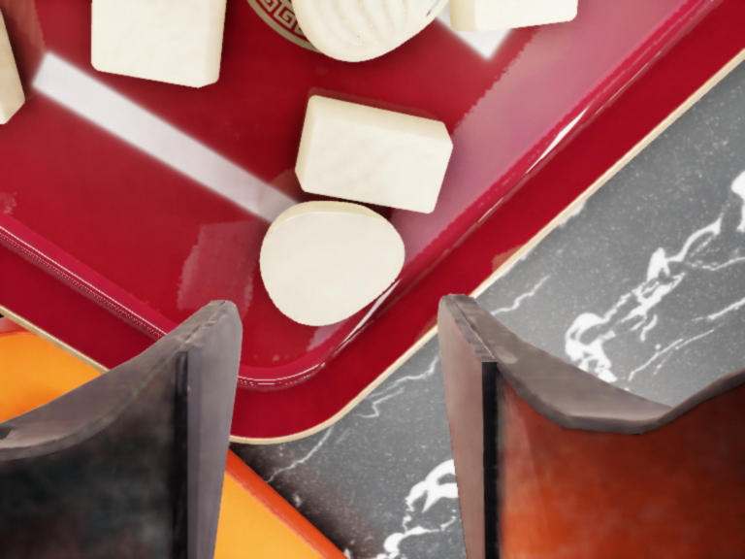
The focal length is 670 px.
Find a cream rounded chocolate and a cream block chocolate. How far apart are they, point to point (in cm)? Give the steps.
Cream rounded chocolate: pixel (322, 251), depth ≈ 16.7 cm
Cream block chocolate: pixel (371, 146), depth ≈ 15.6 cm
Difference across the image ≈ 2.7 cm
Depth difference = 16.7 − 15.6 = 1.1 cm
Total distance = √(difference across the image² + depth difference²) = √(2.7² + 1.1²) = 2.9 cm
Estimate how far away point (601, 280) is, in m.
0.205
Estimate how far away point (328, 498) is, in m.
0.235
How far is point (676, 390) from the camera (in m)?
0.232
